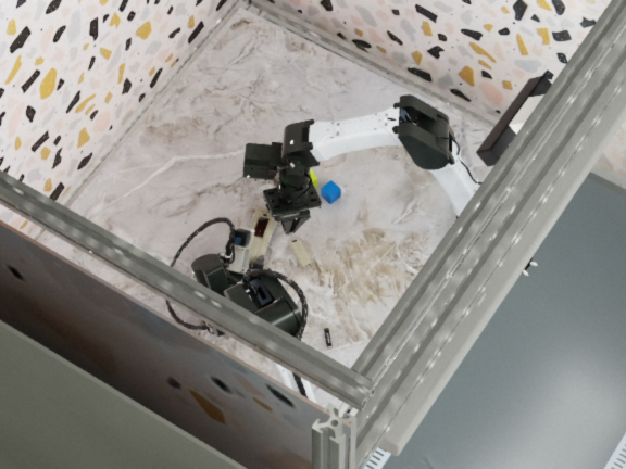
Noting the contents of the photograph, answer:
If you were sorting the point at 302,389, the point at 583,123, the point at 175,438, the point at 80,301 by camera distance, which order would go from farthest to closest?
the point at 302,389 > the point at 583,123 > the point at 80,301 > the point at 175,438

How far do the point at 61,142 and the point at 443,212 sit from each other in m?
0.787

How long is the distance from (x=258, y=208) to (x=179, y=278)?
1.414 m

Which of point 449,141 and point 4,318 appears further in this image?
point 449,141

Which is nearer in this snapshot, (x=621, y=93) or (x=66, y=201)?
(x=621, y=93)

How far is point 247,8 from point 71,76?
1.999ft

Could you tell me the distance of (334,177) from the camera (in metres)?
3.621

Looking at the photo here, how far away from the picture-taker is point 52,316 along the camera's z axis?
7.806 feet

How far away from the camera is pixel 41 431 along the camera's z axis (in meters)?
2.385

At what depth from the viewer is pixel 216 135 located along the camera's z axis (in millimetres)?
3677

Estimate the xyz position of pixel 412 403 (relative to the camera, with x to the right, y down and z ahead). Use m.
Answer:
(0.131, 0.223, 2.311)

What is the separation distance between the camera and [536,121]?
2273 mm

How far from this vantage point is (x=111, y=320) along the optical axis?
88.95 inches

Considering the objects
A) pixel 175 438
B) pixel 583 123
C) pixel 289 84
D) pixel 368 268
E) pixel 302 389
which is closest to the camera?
pixel 175 438

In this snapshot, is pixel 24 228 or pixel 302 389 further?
pixel 24 228

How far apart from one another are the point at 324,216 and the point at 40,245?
141.7 cm

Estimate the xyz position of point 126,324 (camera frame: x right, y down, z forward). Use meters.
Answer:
(-0.238, 0.115, 2.236)

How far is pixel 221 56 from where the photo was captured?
3.785m

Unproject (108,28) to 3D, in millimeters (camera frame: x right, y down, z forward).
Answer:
(-403, -406, 3444)

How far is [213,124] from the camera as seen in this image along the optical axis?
145.35 inches

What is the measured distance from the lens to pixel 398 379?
7.478 ft

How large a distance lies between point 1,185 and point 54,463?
455mm

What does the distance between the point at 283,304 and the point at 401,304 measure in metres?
0.937
